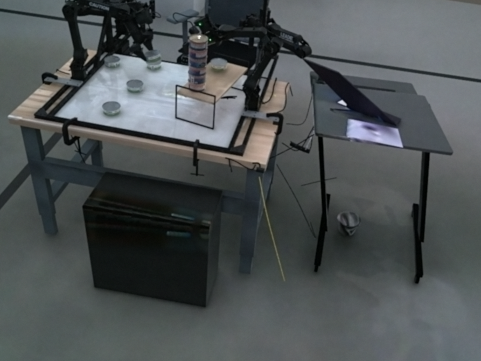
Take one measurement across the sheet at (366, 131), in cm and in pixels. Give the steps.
True span ≈ 23.5 cm
Opposite edges: (346, 127), (400, 138)
Span in the image = sqrt((400 - 346)^2 + (138 - 127)^2) = 55 px
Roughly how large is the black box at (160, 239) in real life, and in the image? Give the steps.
True span ≈ 64.5 cm
Opposite edges: (85, 227), (219, 249)
Span in the image = sqrt((219 - 85)^2 + (249 - 227)^2) = 136 px
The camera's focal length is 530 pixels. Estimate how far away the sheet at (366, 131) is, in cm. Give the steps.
Distance = focal length * true span / span in the image = 530 * 23.5 / 55 = 226.5 cm
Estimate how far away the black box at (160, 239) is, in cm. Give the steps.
Distance = focal length * true span / span in the image = 530 * 64.5 / 136 = 251.4 cm
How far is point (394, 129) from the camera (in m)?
2.39
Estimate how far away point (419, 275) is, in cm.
285.7
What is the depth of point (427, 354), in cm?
256.1
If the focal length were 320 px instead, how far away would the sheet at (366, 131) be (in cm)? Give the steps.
Distance = focal length * true span / span in the image = 320 * 23.5 / 55 = 136.7 cm
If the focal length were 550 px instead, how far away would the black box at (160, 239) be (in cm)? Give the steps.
Distance = focal length * true span / span in the image = 550 * 64.5 / 136 = 260.8 cm
